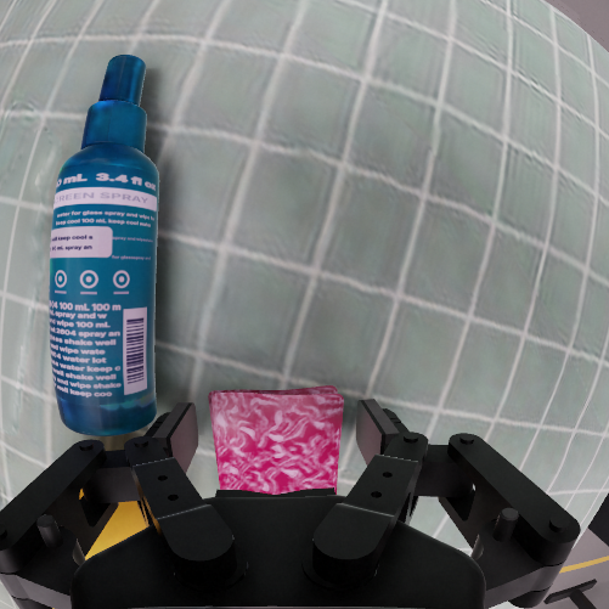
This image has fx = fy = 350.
Tell which is farther away: the blue spray bottle at column 112, row 338 or the spot at column 198, row 506.

blue spray bottle at column 112, row 338

Say the depth of the spot at column 116, row 243. Measure in inches.

4.1

Along the viewing direction, how far away is the spot at column 286, row 462 in inches?

5.9

Estimate the distance between the camera and the spot at column 263, row 463. Measure in inches.

5.9

